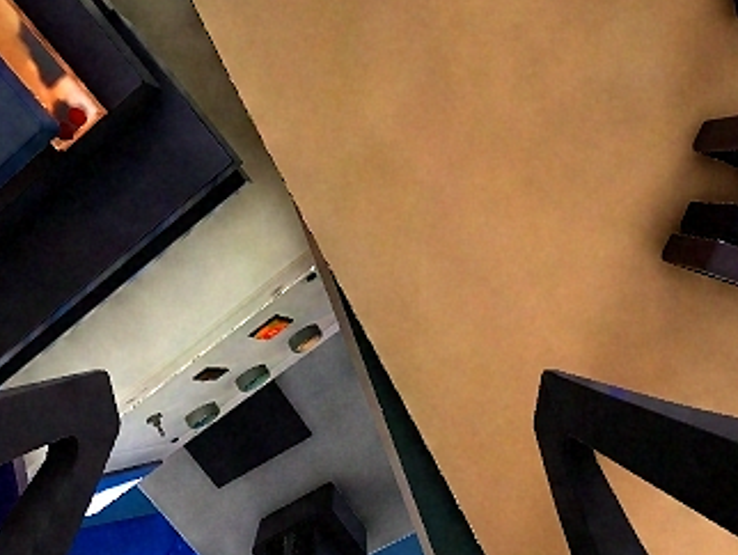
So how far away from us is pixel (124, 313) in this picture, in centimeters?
30.0 cm
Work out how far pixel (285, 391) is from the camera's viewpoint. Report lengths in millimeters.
804 mm
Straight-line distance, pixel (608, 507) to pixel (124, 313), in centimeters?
29.2 cm
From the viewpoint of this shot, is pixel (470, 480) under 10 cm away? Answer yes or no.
No
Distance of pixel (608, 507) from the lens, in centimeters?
8.0 cm
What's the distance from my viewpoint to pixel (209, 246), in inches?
11.6 in
